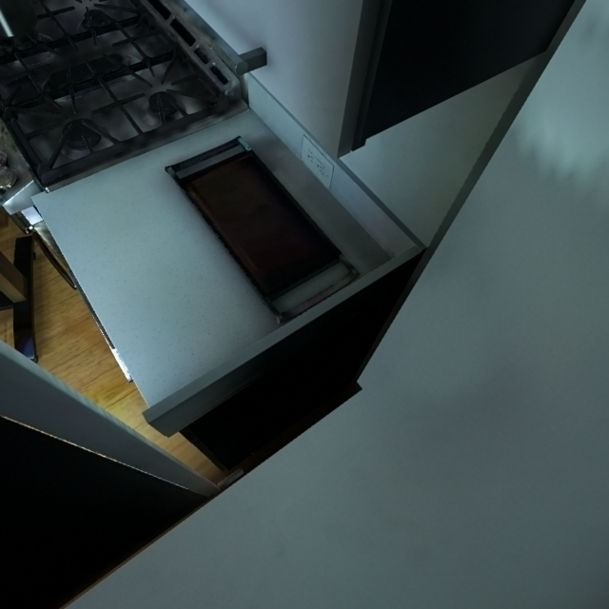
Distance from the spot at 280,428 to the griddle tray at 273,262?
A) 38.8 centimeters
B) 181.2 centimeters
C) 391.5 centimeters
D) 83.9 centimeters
D)

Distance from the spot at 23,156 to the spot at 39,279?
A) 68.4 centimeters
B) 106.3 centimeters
B)

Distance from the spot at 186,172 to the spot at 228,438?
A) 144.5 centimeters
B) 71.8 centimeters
B)

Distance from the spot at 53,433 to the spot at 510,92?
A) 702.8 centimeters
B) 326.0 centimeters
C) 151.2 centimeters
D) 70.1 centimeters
D)

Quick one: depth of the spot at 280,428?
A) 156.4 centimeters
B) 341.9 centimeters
A)

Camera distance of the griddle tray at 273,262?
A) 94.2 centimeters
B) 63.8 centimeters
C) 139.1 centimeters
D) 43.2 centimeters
A)

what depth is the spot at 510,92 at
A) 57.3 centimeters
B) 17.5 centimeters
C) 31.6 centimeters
A)

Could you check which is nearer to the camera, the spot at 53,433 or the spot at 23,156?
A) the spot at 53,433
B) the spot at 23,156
A)

